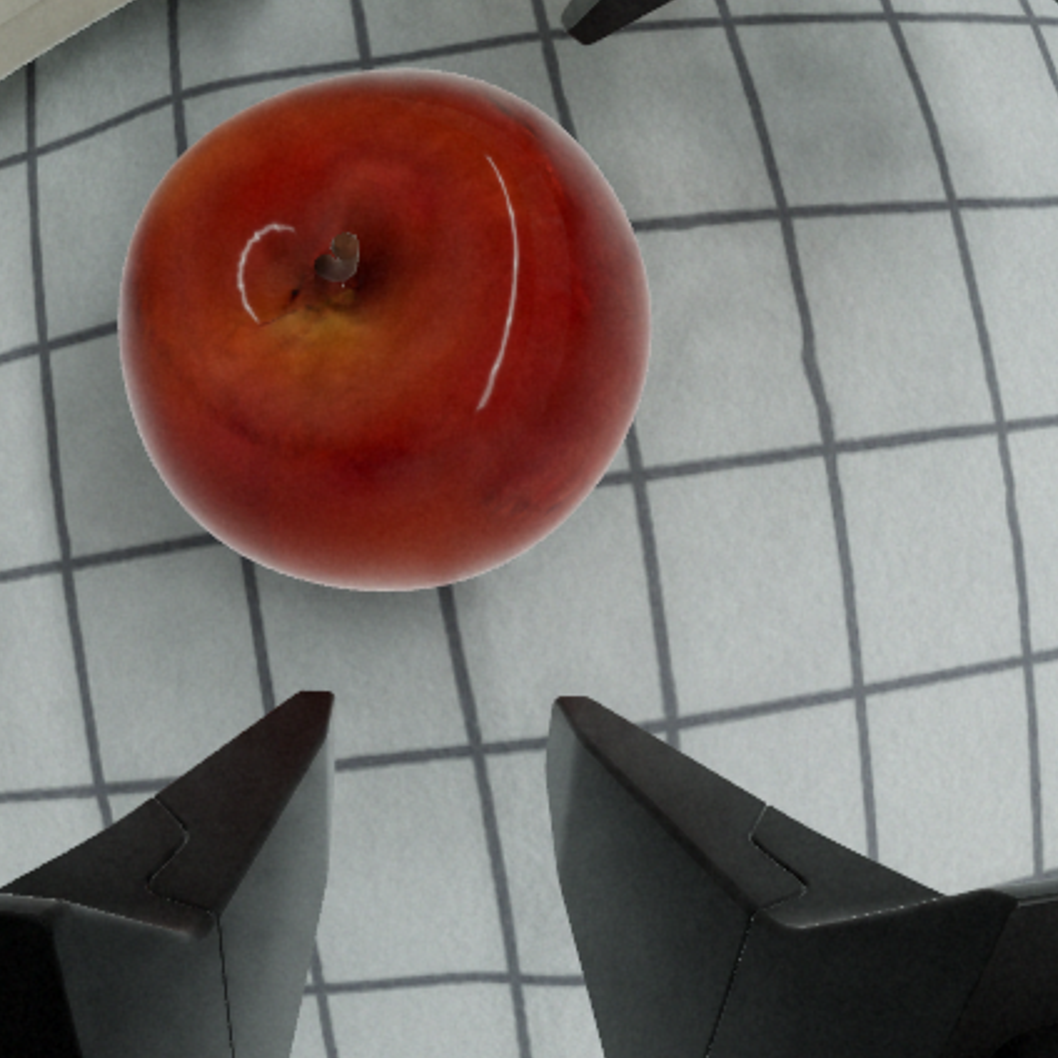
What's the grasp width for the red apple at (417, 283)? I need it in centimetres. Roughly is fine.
7 centimetres.
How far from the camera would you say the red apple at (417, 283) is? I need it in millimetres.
109 millimetres.
